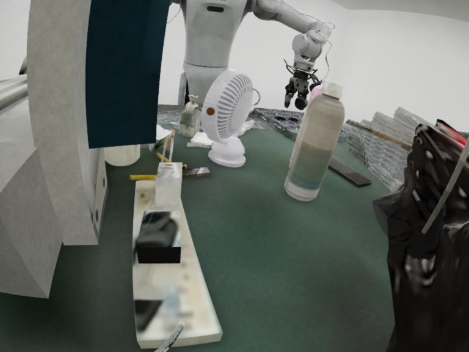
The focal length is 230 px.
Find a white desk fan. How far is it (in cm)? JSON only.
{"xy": [221, 113], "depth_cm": 42.2}
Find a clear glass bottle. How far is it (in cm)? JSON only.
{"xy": [187, 118], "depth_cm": 59.8}
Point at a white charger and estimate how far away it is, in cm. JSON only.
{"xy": [166, 192], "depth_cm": 30.1}
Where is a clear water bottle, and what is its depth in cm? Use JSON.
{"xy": [322, 130], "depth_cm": 36.4}
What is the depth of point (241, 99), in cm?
44.0
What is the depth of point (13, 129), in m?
0.185
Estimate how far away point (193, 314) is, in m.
0.186
